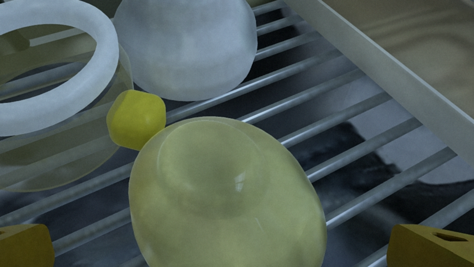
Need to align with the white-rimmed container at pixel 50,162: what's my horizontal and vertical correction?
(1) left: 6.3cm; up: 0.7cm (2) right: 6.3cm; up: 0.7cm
1
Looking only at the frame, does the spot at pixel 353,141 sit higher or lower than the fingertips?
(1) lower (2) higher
2
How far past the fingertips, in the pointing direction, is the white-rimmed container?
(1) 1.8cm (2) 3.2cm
2
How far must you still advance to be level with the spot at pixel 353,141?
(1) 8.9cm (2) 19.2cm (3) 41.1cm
2
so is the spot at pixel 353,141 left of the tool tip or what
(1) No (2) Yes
1
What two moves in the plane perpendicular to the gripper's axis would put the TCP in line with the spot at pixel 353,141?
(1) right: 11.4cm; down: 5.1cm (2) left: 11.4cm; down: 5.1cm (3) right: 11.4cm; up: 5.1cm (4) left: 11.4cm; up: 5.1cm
1
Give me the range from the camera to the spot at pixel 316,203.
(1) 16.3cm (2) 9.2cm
2
